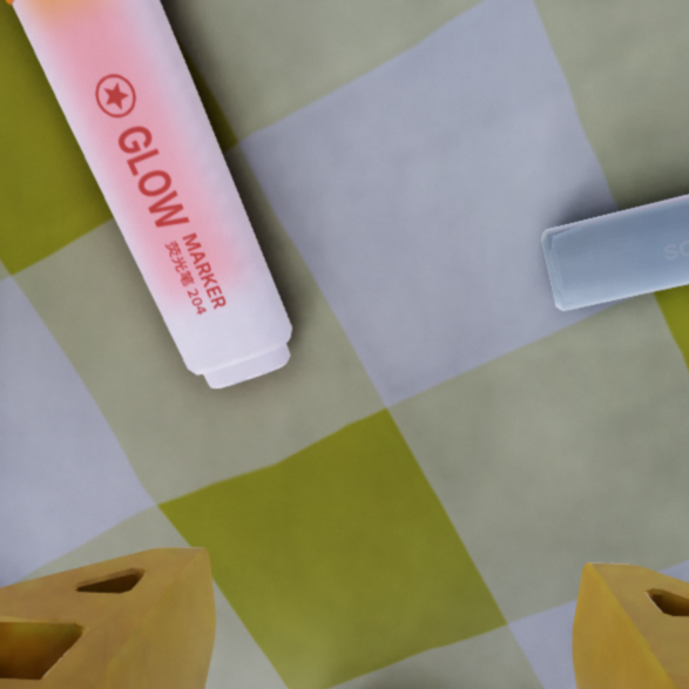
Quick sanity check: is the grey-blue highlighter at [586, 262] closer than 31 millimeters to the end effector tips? No
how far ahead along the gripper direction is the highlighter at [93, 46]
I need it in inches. 3
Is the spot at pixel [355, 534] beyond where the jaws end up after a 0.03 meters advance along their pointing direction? Yes
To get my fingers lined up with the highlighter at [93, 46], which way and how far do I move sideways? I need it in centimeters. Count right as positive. -5
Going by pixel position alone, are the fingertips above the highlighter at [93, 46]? No
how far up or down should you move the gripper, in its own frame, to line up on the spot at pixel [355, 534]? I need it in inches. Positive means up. -2
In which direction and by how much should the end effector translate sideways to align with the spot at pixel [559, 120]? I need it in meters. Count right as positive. +0.03
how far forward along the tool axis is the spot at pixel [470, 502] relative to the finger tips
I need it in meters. 0.07
